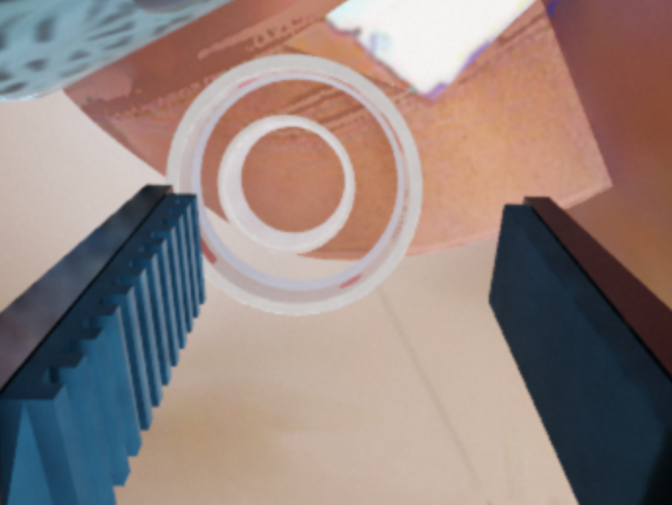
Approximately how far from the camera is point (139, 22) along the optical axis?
185 mm

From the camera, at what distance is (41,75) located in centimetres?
18.9

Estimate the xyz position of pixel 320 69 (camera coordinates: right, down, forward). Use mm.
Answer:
(-5, -55, 192)

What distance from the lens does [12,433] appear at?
4.1 centimetres

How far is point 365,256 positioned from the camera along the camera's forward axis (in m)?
0.239

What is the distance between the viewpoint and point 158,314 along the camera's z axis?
0.217 feet

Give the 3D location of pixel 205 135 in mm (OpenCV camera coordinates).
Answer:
(-47, -41, 225)

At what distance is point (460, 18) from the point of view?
0.212m

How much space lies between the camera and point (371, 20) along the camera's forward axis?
0.222m

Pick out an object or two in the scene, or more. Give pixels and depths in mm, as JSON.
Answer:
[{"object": "white ring", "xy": [298, 244], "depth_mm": 208}, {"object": "white tape roll", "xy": [279, 63], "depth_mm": 192}]

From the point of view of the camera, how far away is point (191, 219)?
0.083 meters

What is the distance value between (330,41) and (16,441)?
0.204 meters
